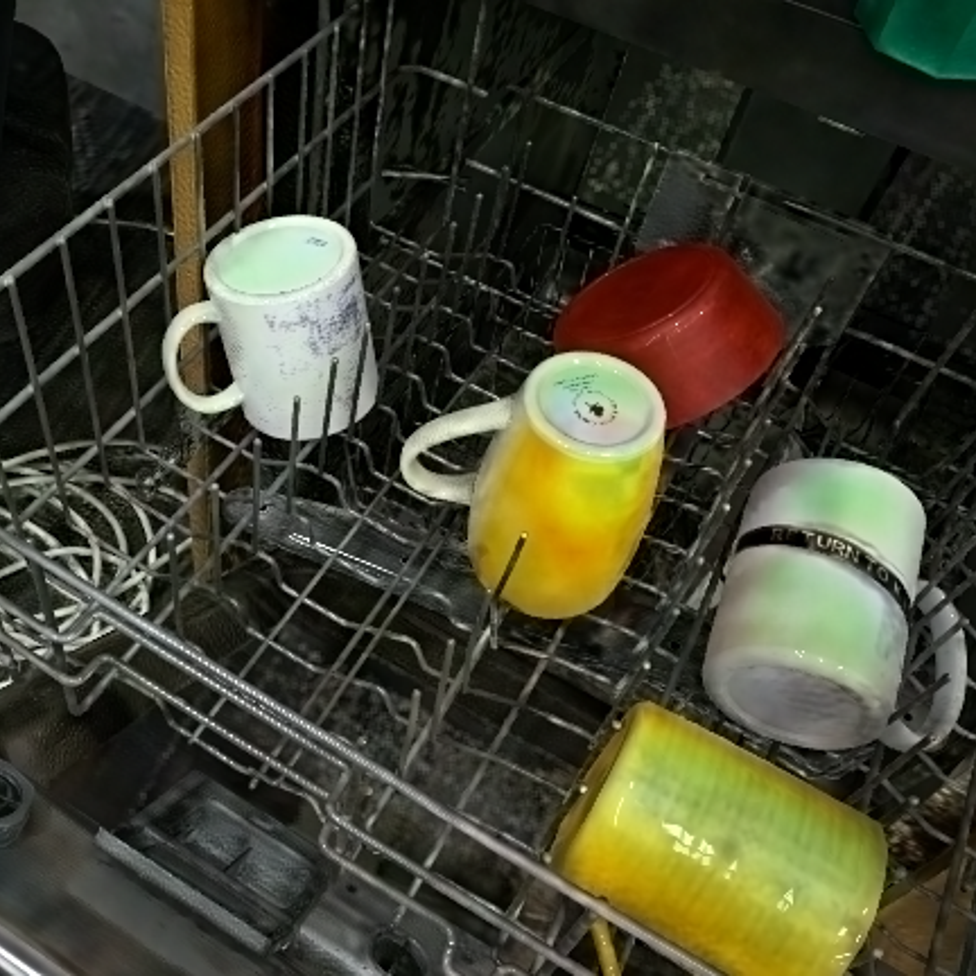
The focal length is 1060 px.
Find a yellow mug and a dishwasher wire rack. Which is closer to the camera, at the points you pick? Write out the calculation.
Yellow mug: at (590, 428), depth: about 46.0 cm
Dishwasher wire rack: at (710, 199), depth: about 62.5 cm
Comparison: 46.0 < 62.5
Closer to the camera: yellow mug
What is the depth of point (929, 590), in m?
0.526
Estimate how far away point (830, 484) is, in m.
0.506
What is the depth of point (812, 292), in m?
0.630
